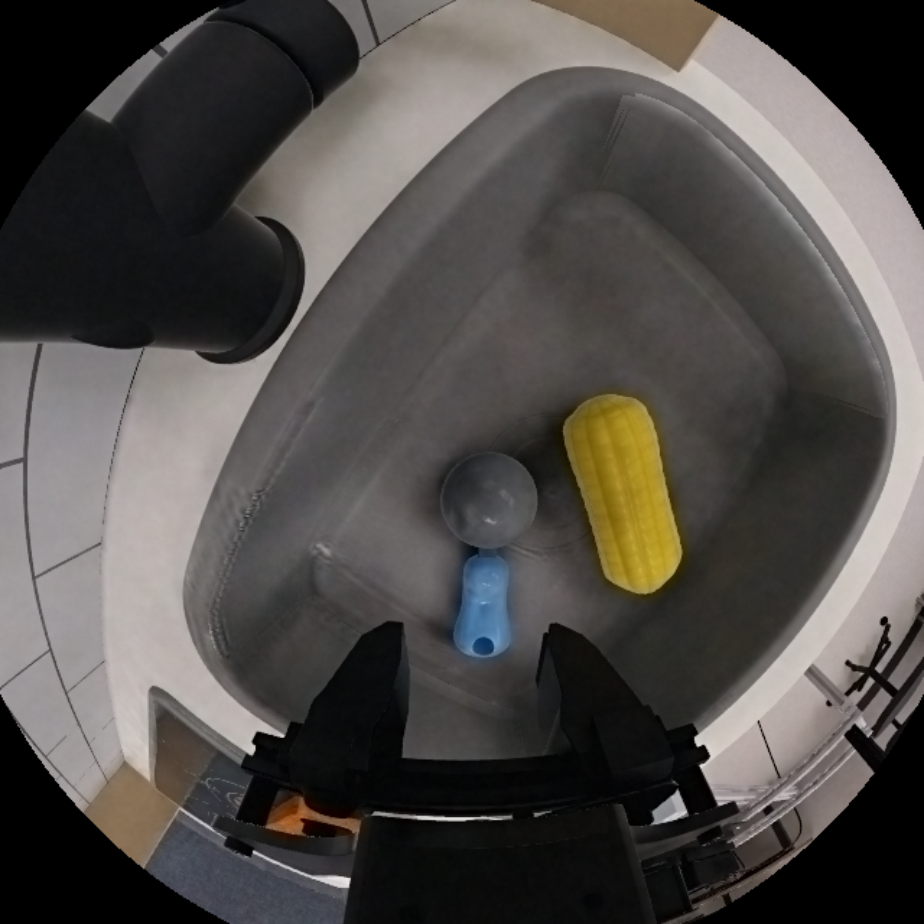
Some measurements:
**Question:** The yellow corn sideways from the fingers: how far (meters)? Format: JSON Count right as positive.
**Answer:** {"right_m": 0.053}

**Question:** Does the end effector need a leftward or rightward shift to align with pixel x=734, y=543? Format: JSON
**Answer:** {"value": "right"}

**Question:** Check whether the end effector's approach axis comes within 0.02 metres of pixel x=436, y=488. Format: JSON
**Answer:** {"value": false}

